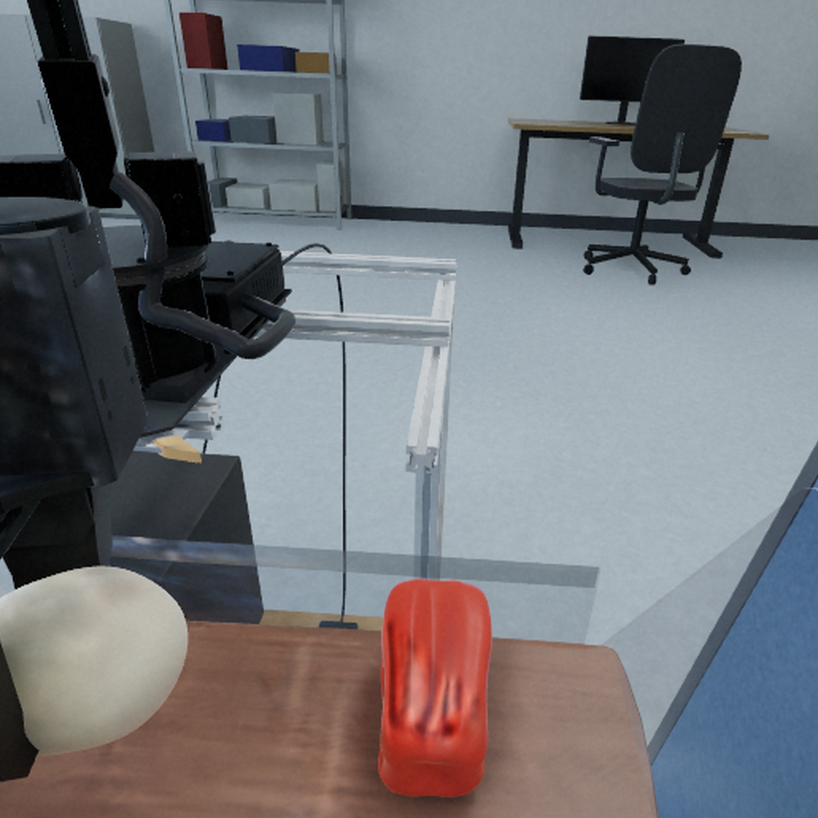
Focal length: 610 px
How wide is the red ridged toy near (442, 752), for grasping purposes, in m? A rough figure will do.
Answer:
0.03
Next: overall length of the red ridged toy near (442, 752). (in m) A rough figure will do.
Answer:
0.07
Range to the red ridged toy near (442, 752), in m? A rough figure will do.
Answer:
0.18
